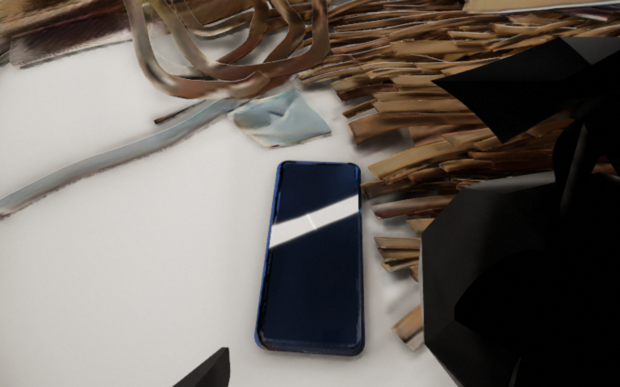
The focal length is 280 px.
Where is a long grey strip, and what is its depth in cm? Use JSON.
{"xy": [13, 201], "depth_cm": 28.1}
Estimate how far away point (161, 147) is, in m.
0.31
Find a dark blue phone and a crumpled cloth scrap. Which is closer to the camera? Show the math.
Dark blue phone: pixel (323, 200), depth ≈ 26.0 cm
Crumpled cloth scrap: pixel (270, 115), depth ≈ 32.1 cm
Depths: 26.0 < 32.1
Answer: dark blue phone
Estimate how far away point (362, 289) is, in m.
0.22
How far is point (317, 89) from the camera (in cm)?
34.0
